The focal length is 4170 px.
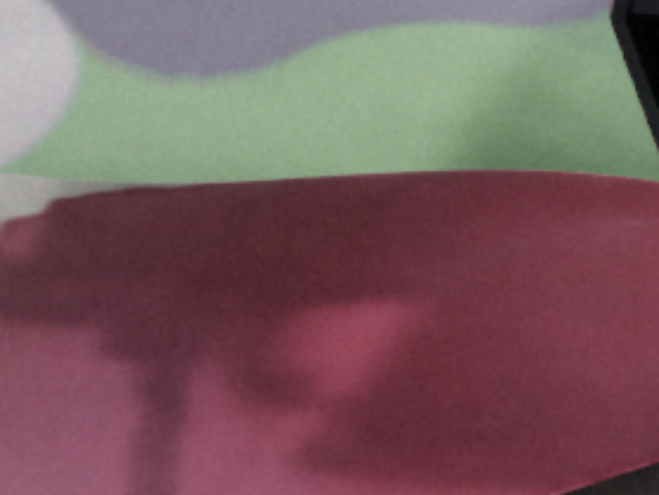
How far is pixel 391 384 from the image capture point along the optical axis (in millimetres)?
503

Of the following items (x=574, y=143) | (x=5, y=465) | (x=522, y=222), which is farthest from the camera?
(x=574, y=143)

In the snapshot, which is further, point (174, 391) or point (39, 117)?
point (39, 117)

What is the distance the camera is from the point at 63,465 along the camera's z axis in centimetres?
49.1

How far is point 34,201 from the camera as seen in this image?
0.562m

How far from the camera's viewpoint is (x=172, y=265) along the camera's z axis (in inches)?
21.40

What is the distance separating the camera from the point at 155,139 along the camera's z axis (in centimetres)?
59.2

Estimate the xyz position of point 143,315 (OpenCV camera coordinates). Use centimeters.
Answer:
(-2.4, 0.9, 52.9)

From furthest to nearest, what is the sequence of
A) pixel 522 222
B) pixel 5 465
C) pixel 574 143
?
pixel 574 143, pixel 522 222, pixel 5 465

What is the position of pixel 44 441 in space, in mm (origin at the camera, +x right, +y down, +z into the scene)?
(-34, 23, 497)

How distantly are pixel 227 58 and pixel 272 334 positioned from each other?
96mm

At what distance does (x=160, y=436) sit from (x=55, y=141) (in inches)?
4.05

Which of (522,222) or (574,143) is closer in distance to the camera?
(522,222)

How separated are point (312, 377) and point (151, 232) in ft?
0.177

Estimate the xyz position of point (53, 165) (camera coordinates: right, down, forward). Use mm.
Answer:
(-39, -12, 586)

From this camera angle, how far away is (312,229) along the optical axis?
21.68 inches

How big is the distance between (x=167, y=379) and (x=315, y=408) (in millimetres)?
22

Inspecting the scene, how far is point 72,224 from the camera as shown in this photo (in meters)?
0.556

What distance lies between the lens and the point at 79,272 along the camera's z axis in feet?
1.777

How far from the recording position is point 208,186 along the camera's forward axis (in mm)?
568

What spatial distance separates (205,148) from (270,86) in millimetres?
18

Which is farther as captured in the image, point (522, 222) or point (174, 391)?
point (522, 222)
